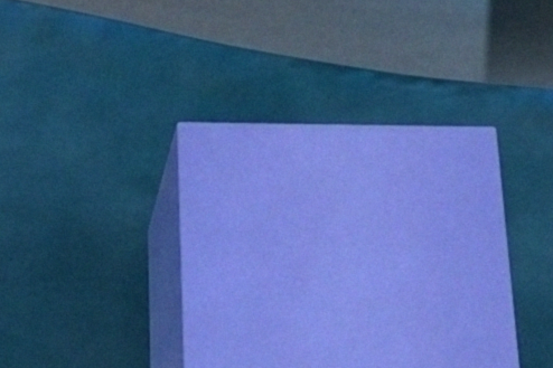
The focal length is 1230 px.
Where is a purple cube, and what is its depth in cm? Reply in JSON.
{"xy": [266, 296], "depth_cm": 25.8}
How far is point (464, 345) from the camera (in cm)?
25.8
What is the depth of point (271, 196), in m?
0.264
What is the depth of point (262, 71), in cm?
50.6
